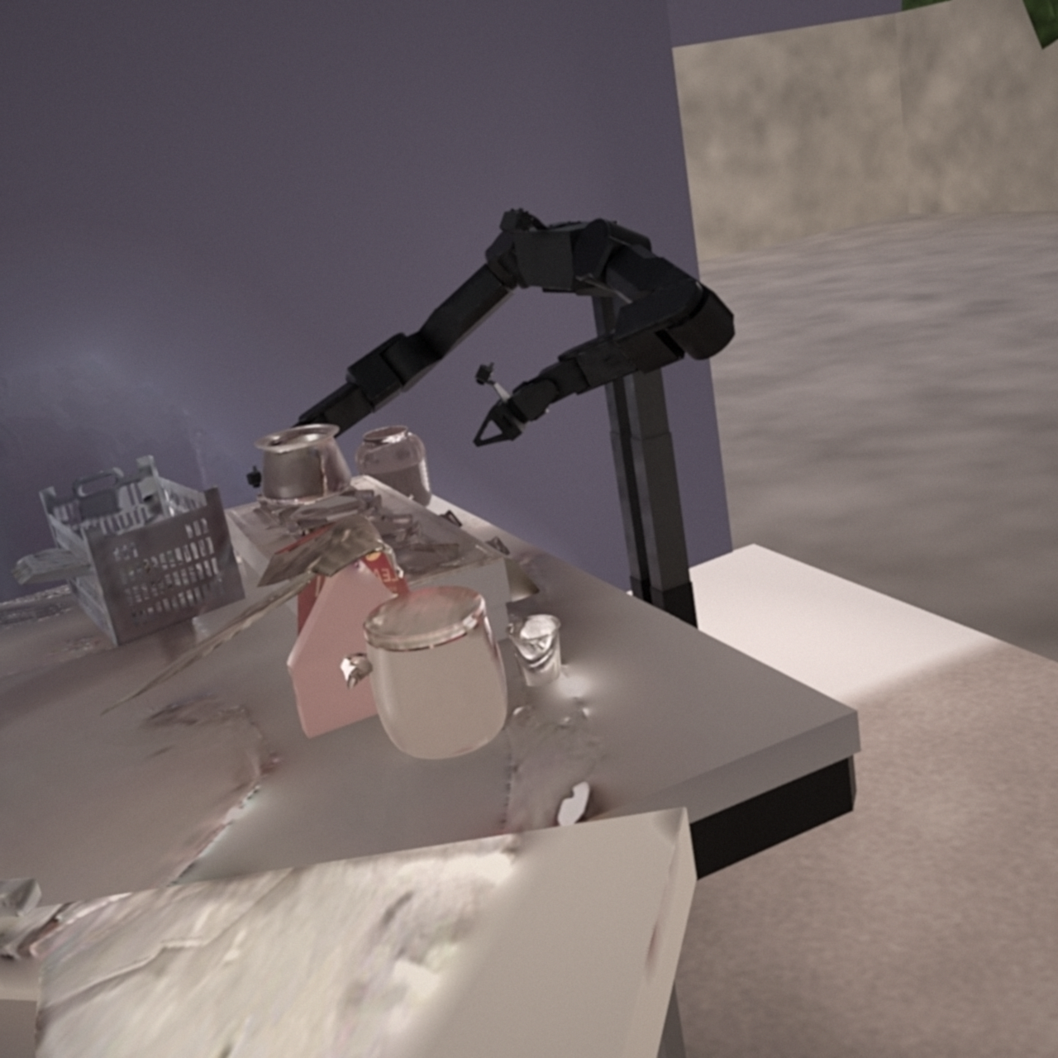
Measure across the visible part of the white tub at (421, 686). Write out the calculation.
Actual size ≈ 17.6 cm
Opposite edges: (376, 707), (504, 677)
Size in pixels = √((504 - 376)² + (707 - 677)²) = 131 px
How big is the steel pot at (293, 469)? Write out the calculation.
Actual size ≈ 15.9 cm
Opposite edges: (262, 474), (343, 457)
Size in pixels = √((343 - 262)² + (474 - 457)²) = 83 px
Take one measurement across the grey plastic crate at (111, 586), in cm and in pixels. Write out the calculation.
Actual size ≈ 36.3 cm
Opposite edges: (33, 583), (226, 520)
Size in pixels = √((226 - 33)² + (583 - 520)²) = 203 px
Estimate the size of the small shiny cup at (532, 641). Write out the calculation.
Actual size ≈ 10.7 cm
Opposite edges: (532, 615), (532, 685)
Size in pixels = 685 - 615 = 70 px
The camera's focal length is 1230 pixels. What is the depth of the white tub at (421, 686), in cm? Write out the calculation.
Depth = focal length × actual size / size in pixels = 1230 × 17.6 / 131 = 165.3 cm
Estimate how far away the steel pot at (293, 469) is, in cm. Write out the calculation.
Depth = focal length × actual size / size in pixels = 1230 × 15.9 / 83 = 235.6 cm
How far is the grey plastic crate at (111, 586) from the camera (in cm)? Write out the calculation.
Depth = focal length × actual size / size in pixels = 1230 × 36.3 / 203 = 219.9 cm
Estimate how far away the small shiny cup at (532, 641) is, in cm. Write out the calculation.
Depth = focal length × actual size / size in pixels = 1230 × 10.7 / 70 = 188.0 cm
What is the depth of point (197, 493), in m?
2.447
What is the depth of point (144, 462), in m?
2.648
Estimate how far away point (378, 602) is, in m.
1.783
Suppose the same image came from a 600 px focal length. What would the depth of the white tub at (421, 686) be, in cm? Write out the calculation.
Depth = focal length × actual size / size in pixels = 600 × 17.6 / 131 = 80.6 cm
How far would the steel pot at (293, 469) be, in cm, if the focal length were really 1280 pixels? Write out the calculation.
Depth = focal length × actual size / size in pixels = 1280 × 15.9 / 83 = 245.2 cm
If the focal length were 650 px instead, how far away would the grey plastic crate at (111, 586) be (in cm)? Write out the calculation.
Depth = focal length × actual size / size in pixels = 650 × 36.3 / 203 = 116.2 cm
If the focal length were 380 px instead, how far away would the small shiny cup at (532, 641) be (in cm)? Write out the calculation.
Depth = focal length × actual size / size in pixels = 380 × 10.7 / 70 = 58.1 cm
